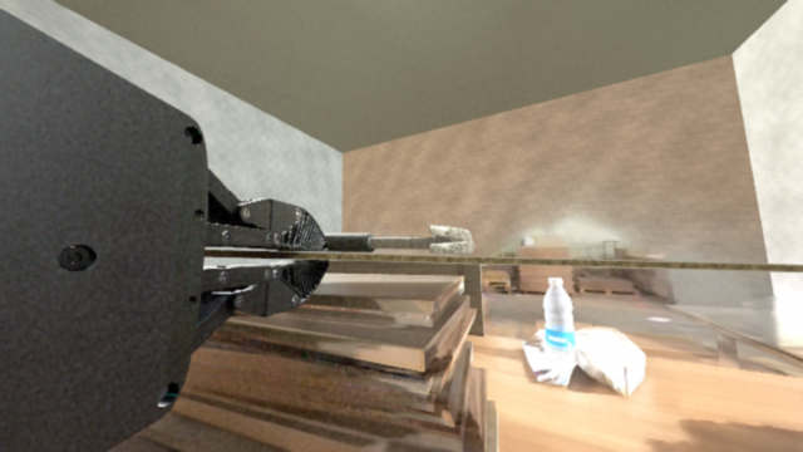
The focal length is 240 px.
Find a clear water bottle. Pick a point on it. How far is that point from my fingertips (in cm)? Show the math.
Where the fingertips would meet: pixel (313, 255), depth ≈ 19.3 cm
Clear water bottle: pixel (563, 339), depth ≈ 60.5 cm
Ahead = object depth - fingertip depth = 60.5 - 19.3 = 41.2 cm
Right of the fingertips ≈ 47.3 cm
Down from the fingertips ≈ 25.9 cm
Total distance = sqrt(ahead^2 + right^2 + down^2) = sqrt(41.2^2 + 47.3^2 + 25.9^2) = 67.9 cm
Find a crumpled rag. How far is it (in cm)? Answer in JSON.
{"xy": [611, 355], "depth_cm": 54.1}
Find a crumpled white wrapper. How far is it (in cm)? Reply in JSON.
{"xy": [547, 367], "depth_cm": 55.6}
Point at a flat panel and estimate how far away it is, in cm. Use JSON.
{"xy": [517, 260], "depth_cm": 15.1}
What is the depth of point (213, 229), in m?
0.090
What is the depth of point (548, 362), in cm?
56.9
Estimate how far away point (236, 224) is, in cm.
11.5
